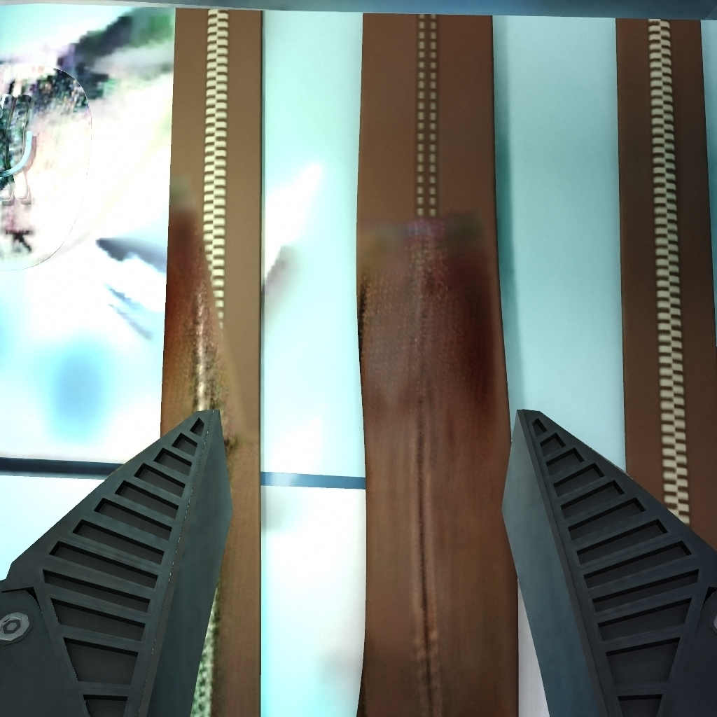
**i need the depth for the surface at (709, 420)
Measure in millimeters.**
186 mm

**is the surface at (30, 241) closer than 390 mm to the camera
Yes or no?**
Yes

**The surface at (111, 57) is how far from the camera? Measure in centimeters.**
21.7 cm

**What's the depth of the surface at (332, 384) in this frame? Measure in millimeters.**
193 mm

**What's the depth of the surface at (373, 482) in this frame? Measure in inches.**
7.2 in

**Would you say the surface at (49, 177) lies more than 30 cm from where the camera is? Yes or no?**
No

